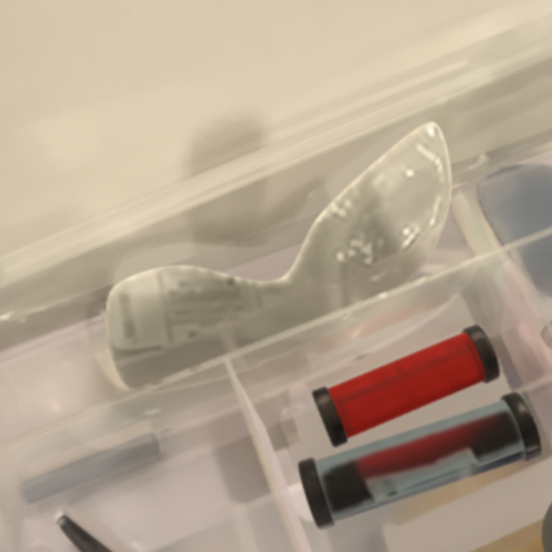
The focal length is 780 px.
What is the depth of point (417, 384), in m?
0.232
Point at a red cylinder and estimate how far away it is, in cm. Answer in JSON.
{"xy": [356, 403], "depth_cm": 23.0}
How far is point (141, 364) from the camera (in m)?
0.222
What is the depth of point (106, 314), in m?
0.221
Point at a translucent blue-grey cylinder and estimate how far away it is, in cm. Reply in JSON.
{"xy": [379, 480], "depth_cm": 21.7}
